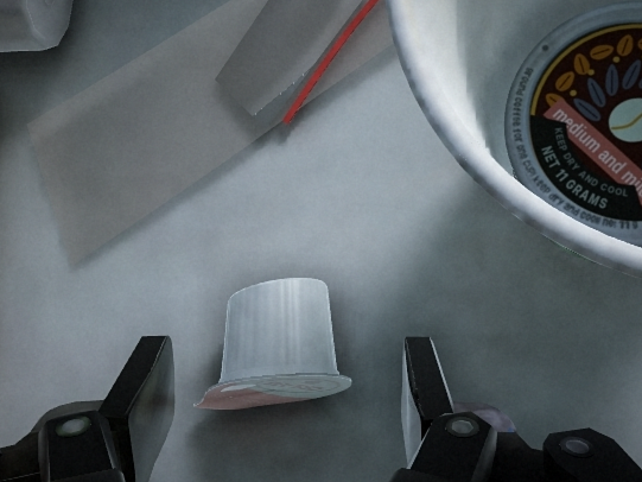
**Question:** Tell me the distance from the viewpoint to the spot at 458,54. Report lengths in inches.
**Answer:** 5.1 inches

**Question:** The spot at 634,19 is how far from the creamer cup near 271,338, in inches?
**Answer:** 4.2 inches

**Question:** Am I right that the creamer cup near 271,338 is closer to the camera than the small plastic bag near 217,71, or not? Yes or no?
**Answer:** Yes

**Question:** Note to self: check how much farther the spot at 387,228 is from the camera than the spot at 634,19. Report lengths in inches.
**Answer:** 2.3 inches

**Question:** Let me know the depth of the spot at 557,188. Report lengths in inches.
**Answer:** 5.9 inches

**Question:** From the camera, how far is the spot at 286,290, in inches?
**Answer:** 7.4 inches

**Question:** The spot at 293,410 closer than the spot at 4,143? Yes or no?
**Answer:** Yes

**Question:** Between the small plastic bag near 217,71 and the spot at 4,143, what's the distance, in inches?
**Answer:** 3.0 inches

